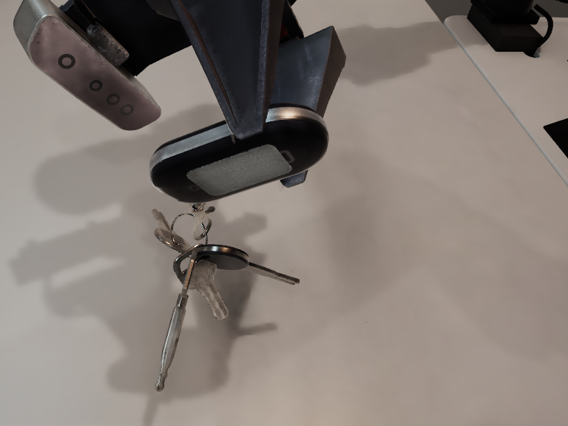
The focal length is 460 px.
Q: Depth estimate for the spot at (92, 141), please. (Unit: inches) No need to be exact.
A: Roughly 15 inches.
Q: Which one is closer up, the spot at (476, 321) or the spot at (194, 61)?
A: the spot at (476, 321)
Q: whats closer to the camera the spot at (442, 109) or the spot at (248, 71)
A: It looks like the spot at (248, 71) is nearer.
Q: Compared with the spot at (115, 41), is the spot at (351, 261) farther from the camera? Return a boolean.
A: true
